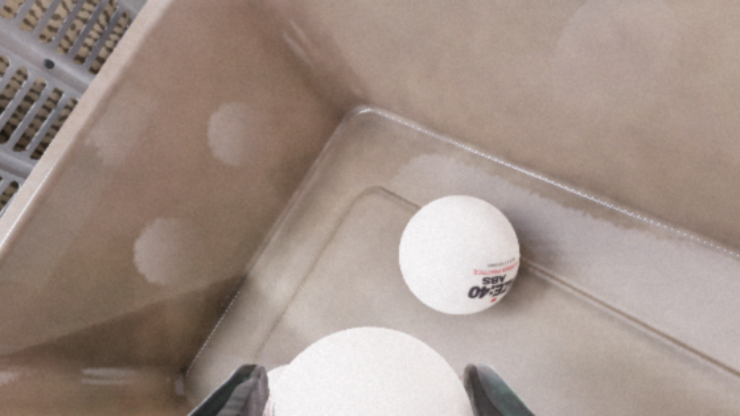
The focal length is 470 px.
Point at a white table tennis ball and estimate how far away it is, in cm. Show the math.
Location: (476, 272)
Opposite edges: (399, 254), (519, 254)
Span in pixels = 519 - 399 = 120 px
Physical span ≈ 3.8 cm
Depth = focal length · physical span / span in pixels = 470 · 3.8 / 120 = 14.9 cm
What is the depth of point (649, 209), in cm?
15.4
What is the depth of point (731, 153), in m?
0.12
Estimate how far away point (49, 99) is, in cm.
49.9
